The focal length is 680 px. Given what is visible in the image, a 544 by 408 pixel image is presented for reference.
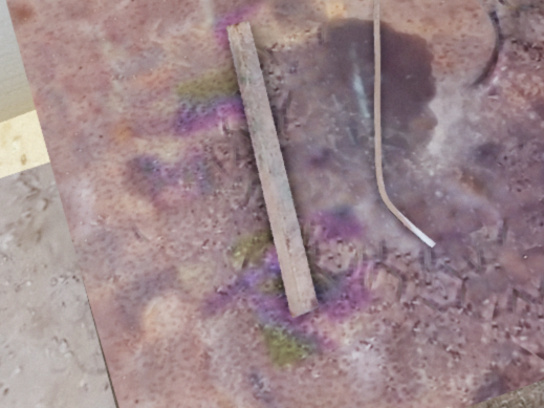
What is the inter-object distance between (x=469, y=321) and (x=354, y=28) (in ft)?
0.937

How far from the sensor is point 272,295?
1.874 ft

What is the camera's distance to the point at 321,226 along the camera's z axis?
58.6 centimetres

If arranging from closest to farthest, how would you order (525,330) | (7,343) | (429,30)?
1. (525,330)
2. (429,30)
3. (7,343)

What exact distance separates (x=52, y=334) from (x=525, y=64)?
1.149m

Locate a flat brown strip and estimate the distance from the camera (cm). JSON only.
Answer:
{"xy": [240, 47], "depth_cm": 63.4}

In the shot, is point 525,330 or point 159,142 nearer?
point 525,330

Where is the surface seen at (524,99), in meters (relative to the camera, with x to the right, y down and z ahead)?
(0.221, -0.092, 0.605)

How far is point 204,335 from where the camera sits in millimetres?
566

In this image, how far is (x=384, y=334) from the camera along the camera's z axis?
0.553m

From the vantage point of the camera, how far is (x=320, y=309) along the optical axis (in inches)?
22.19

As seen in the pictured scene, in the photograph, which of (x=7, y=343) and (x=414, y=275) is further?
(x=7, y=343)

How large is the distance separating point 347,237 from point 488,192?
125 millimetres

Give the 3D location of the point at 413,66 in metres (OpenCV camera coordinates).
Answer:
(0.129, -0.125, 0.625)

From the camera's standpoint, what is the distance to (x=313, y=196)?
0.595 m

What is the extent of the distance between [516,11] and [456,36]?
0.059 meters

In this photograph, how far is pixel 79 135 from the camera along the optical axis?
0.636 meters

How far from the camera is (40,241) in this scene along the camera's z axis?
1.510m

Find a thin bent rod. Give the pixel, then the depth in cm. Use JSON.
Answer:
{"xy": [378, 151], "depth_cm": 59.8}
